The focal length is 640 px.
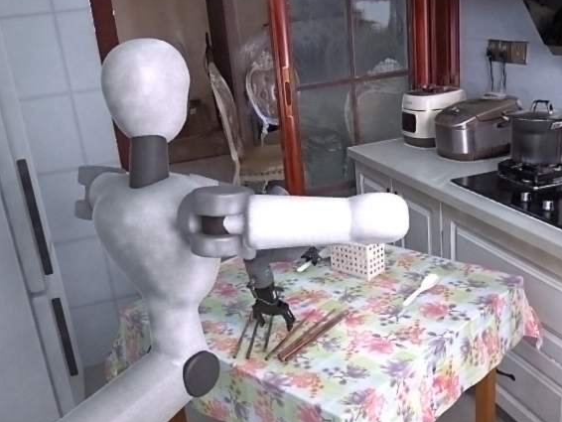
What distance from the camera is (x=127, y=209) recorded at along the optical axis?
49.37 inches

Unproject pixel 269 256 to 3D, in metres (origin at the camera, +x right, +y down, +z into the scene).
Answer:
(-0.025, 0.102, 1.410)

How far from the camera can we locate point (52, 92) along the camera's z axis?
2.63 m

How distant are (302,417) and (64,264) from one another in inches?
70.19

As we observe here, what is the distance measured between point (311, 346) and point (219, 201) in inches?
22.04

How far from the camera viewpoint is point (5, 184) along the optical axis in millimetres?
1977

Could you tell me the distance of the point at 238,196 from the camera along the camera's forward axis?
3.774ft

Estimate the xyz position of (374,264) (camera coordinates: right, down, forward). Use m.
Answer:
(0.279, 0.162, 1.909)

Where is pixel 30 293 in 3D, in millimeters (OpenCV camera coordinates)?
(-835, 277, 2143)

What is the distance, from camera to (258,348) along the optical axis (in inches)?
61.34

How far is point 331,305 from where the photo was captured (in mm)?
1731

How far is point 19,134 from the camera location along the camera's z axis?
2.26m

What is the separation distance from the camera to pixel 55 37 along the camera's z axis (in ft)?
8.47

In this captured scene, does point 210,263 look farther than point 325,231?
Yes

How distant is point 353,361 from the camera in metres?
1.46

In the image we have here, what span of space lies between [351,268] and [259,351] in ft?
1.51

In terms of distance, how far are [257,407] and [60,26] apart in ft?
5.93

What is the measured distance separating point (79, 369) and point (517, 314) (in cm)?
177.2

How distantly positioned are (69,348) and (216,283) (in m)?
0.65
